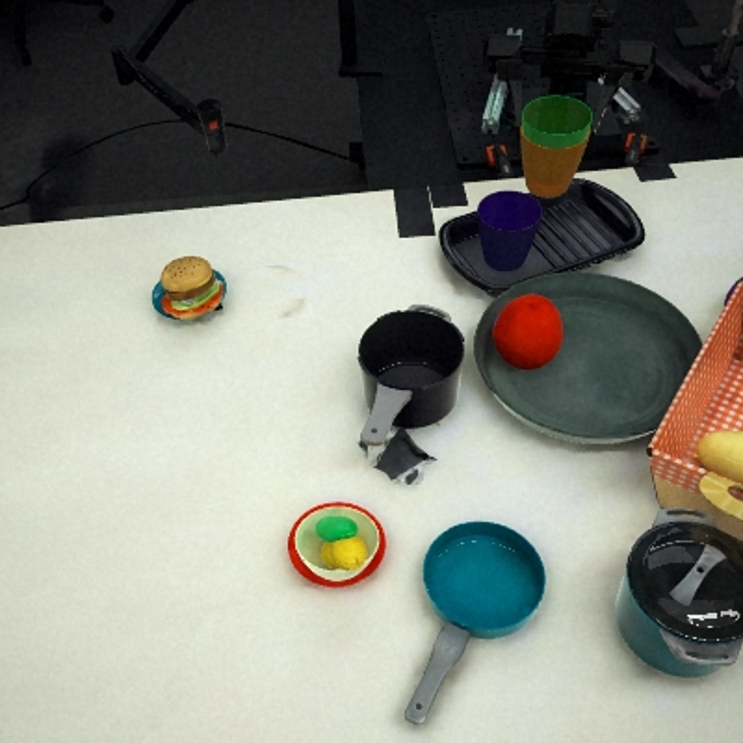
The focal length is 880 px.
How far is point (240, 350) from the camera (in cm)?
108.8
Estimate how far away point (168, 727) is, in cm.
79.4
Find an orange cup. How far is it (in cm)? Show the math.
Location: (543, 166)
Edge pixels: (522, 162), (579, 163)
Span in the image = √((579 - 522)² + (163 - 162)²) = 57 px
Real span ≈ 6.4 cm
Depth = focal length × real span / span in the image = 880 × 6.4 / 57 = 98.8 cm
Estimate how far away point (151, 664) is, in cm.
83.4
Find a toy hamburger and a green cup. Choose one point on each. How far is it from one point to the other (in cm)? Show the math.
Toy hamburger: at (190, 294), depth ≈ 108.1 cm
Green cup: at (547, 117), depth ≈ 104.6 cm
Offset in the image plane ≈ 47.4 cm
Depth offset = 108.1 - 104.6 = 3.5 cm
Distance = √(offset in the image plane² + depth offset²) = √(47.4² + 3.5²) = 47.5 cm
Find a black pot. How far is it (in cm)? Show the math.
Location: (428, 381)
Edge pixels: (408, 306), (414, 428)
Span in the image = √((414 - 408)² + (428 - 306)²) = 122 px
Real span ≈ 13.8 cm
Depth = focal length × real span / span in the image = 880 × 13.8 / 122 = 99.5 cm
